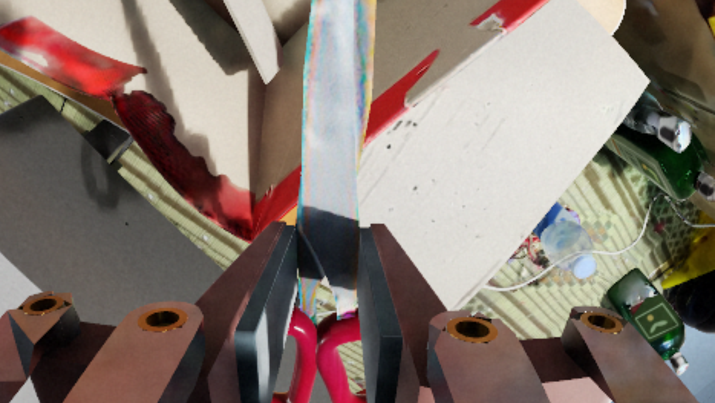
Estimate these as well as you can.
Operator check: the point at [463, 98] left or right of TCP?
Right.

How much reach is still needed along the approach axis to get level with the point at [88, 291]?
180 mm.

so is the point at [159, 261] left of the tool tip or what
Yep.

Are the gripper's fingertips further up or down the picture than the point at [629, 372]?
Up.

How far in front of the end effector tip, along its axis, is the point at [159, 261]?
282 mm.

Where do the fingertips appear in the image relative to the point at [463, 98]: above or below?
Below.

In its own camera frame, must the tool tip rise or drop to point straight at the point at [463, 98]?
Up.

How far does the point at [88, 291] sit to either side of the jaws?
Left 218 mm.

